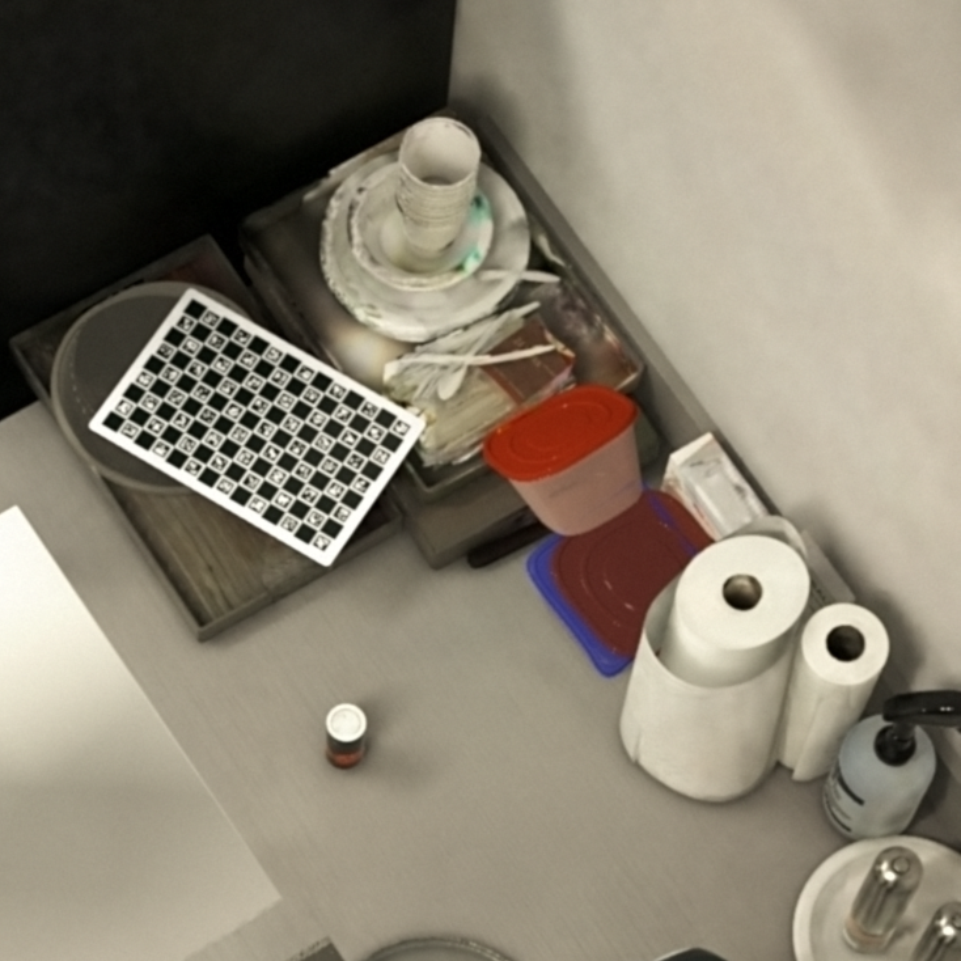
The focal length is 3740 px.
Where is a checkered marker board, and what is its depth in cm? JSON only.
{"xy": [304, 479], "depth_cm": 396.3}
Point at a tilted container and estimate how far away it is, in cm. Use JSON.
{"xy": [581, 492], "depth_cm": 390.7}
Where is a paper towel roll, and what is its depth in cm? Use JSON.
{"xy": [824, 674], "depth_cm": 370.5}
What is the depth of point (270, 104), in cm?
397.6
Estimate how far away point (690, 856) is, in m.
3.924
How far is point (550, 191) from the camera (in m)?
4.093
